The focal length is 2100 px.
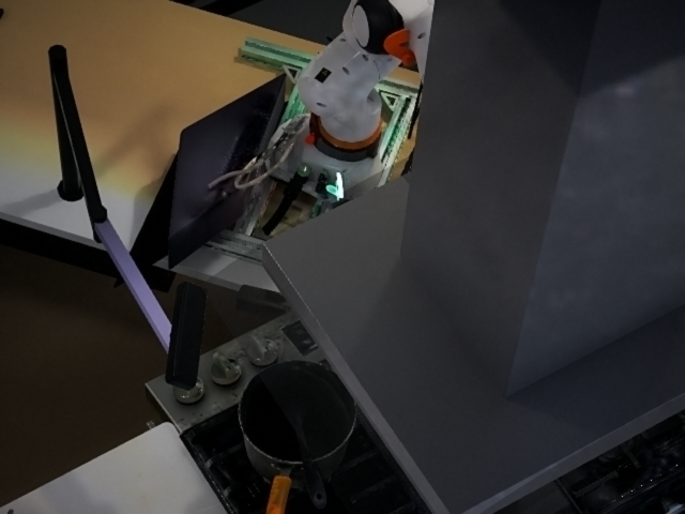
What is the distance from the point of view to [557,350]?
274.7cm

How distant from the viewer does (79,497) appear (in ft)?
11.378

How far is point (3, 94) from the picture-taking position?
4.132 meters

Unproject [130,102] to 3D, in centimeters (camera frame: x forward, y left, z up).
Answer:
(414.1, 41.8, 30.5)

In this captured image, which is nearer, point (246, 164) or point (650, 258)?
point (650, 258)

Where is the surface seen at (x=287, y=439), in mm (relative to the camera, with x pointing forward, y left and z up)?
(3502, 92, -304)

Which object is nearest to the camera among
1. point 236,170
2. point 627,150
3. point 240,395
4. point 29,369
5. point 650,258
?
point 627,150

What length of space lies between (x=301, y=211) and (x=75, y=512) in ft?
2.765

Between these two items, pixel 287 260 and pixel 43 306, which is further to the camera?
pixel 43 306

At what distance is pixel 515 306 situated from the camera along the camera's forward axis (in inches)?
102.57

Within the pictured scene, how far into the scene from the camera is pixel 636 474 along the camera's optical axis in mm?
3560

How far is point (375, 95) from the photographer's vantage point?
3.837 metres

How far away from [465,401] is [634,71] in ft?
2.232

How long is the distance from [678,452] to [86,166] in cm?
112.0

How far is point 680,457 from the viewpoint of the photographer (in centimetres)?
358.2

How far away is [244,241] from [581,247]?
149.8cm

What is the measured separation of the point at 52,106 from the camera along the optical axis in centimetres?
412.4
